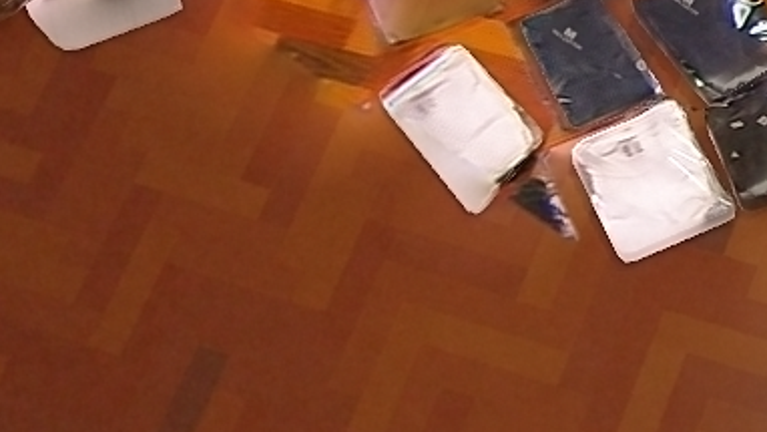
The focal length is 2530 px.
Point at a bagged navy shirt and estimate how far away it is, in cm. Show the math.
Pixel: (583, 57)
Endpoints: (548, 82), (630, 41)
Span in pixels = √((630 - 548)² + (82 - 41)²) = 92 px
Real span ≈ 17.5 cm
Depth = focal length · real span / span in pixels = 2530 · 17.5 / 92 = 481.2 cm
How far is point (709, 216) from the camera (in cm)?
456.9
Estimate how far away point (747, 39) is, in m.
4.712
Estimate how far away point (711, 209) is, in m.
4.574
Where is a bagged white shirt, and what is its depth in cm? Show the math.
Pixel: (494, 139)
Endpoints: (423, 156), (500, 88)
Span in pixels = √((500 - 423)² + (156 - 88)²) = 103 px
Real span ≈ 19.8 cm
Depth = focal length · real span / span in pixels = 2530 · 19.8 / 103 = 486.3 cm
